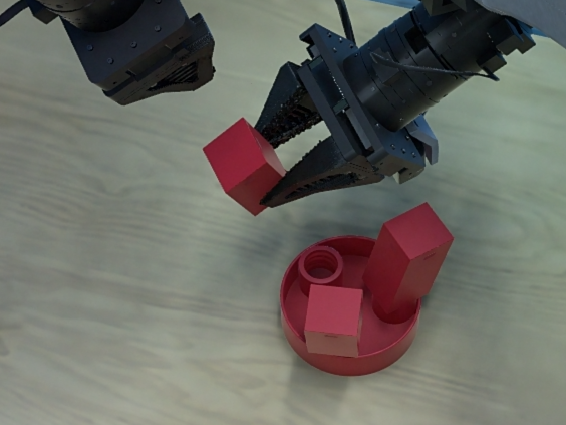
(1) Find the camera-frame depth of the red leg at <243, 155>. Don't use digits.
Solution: Eight hundred thirty-nine millimetres
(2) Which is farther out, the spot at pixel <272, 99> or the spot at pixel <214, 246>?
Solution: The spot at pixel <214, 246>
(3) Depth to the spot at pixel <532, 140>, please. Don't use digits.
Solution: One thousand sixty-seven millimetres
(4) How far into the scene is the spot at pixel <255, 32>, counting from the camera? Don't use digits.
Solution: One thousand one hundred thirty-seven millimetres
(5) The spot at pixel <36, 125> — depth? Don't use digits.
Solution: One thousand eighty-nine millimetres
